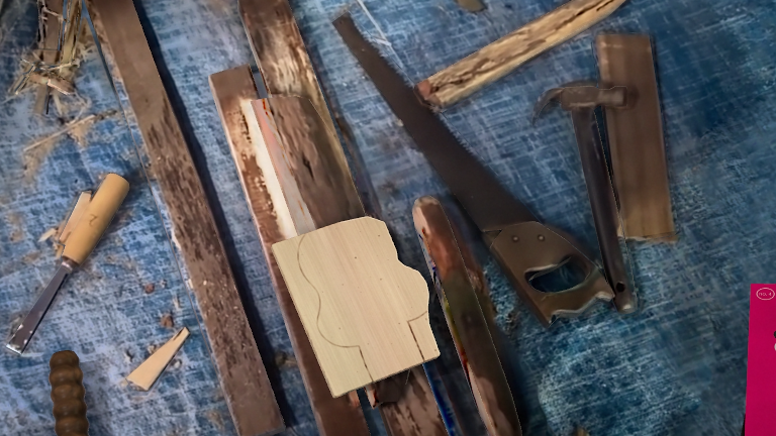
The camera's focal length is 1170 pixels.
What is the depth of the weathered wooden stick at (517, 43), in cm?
154.9
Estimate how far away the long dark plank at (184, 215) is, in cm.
129.2
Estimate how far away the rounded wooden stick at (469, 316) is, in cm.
133.2
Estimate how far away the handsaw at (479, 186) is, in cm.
148.9
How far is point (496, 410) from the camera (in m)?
1.276
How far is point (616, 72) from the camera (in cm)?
150.6
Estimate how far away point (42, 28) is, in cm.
142.9
